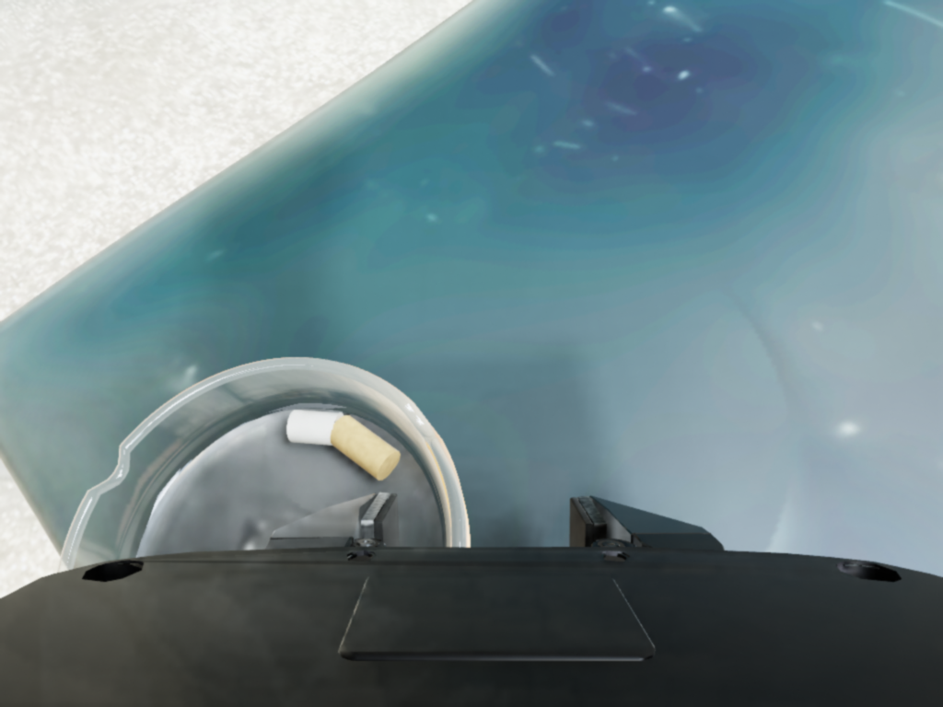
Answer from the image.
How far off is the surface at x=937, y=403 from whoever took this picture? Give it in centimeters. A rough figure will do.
18 centimetres or so.
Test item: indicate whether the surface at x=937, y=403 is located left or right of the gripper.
Right, I think.
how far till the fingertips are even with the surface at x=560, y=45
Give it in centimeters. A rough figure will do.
Something like 13 centimetres.
